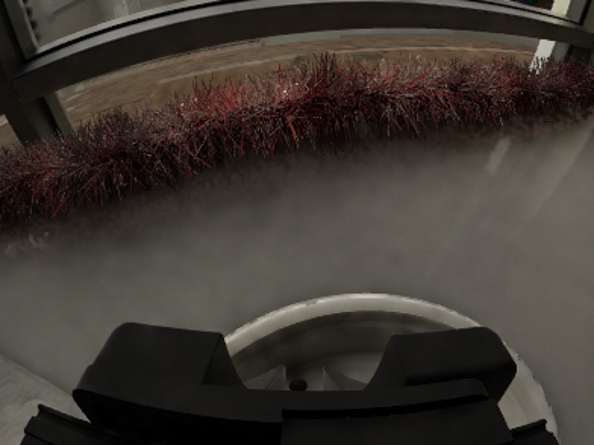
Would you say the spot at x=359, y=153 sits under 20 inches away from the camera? Yes
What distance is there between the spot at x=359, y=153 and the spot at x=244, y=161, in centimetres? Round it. ~10 centimetres
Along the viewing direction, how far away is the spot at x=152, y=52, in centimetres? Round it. ~35 centimetres
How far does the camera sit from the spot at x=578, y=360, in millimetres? ~151 millimetres
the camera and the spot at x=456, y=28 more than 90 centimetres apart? No
